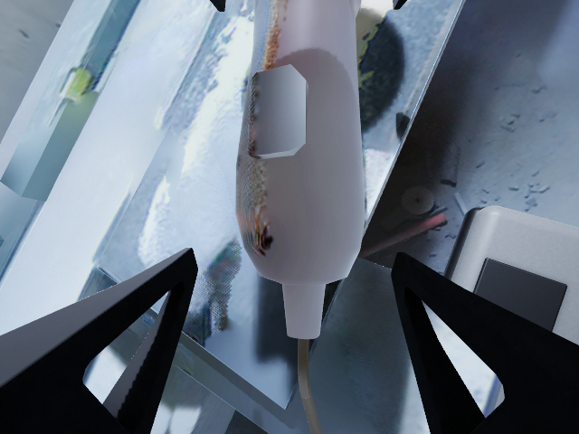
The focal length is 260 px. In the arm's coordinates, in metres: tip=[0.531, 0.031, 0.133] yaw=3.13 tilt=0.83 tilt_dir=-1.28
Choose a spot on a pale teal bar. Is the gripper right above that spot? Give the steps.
Pale teal bar: pixel (89, 45)
Where the gripper would land: (317, 262)
Gap right in the image ≈ -0.240 m
Gap up in the image ≈ 0.218 m
Image right, in the arm's axes = (cos(yaw), sin(yaw)) = (cos(3.13), sin(3.13)) = (-1.000, 0.012)
Image up, in the arm's axes = (-sin(yaw), cos(yaw)) = (-0.012, -1.000)
Move = gap right × image right + gap up × image up = -0.240 × (-1.000, 0.012) + 0.218 × (-0.012, -1.000) = (0.237, -0.221) m
Target = tip + move = (0.531, 0.031) + (0.237, -0.221) = (0.768, -0.190) m
Length of the move = √(0.237² + (-0.221)²) = 0.324 m
Lined up (within 0.02 m)? 0.324 ≥ 0.02, so no
